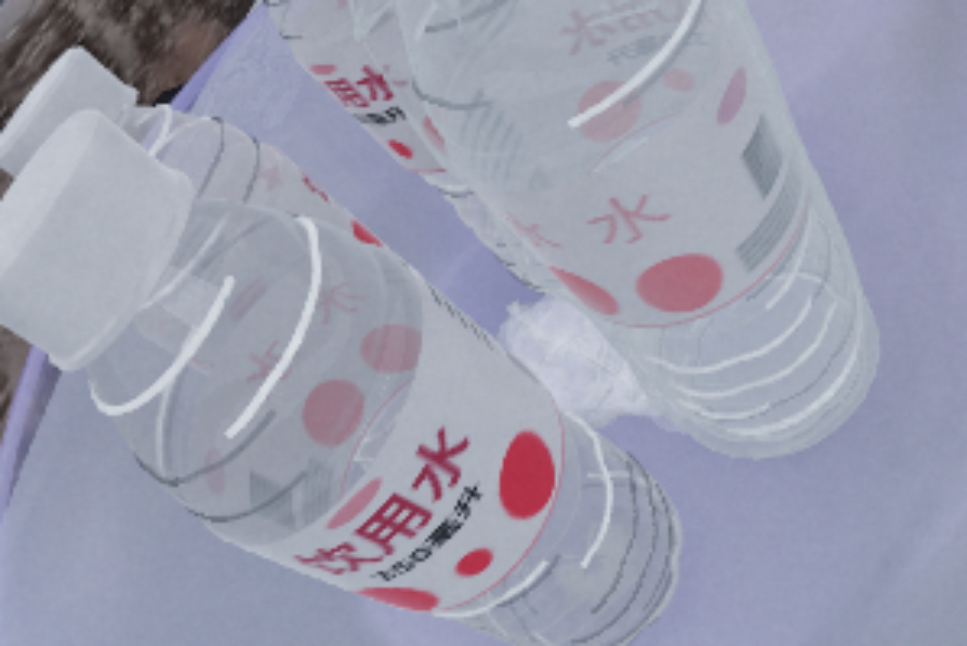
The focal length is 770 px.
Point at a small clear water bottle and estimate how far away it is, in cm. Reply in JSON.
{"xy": [374, 482], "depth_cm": 11.1}
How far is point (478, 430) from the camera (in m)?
0.13
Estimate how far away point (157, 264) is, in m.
0.09
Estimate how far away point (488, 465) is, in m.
0.13
